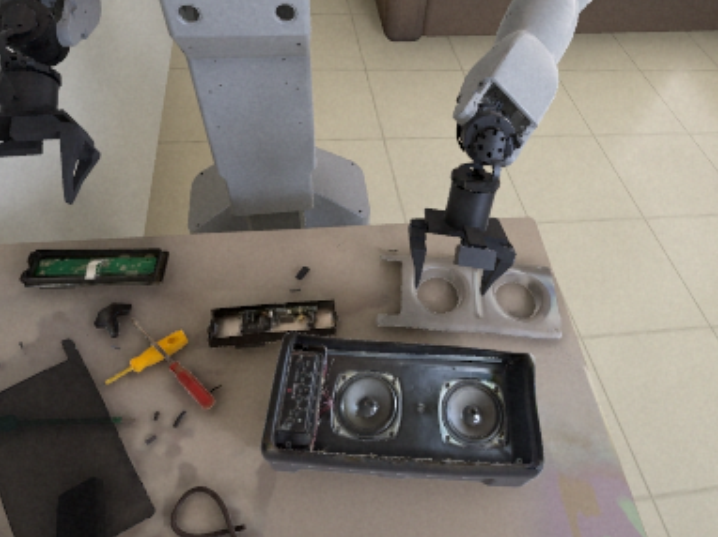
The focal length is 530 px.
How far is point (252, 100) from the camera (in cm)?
87.2
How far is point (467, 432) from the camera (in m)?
0.612
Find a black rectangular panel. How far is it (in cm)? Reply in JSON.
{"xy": [81, 472], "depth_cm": 60.5}
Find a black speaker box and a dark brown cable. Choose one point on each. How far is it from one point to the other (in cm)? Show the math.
Black speaker box: pixel (457, 434), depth ≈ 60.5 cm
Dark brown cable: pixel (173, 524), depth ≈ 60.2 cm
Gap in the image plane ≈ 33.7 cm
Depth gap = 60.5 - 60.2 = 0.3 cm
Straight-line distance = sqrt(gap in the image plane^2 + depth gap^2) = sqrt(33.7^2 + 0.3^2) = 33.7 cm
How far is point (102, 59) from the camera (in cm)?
151.7
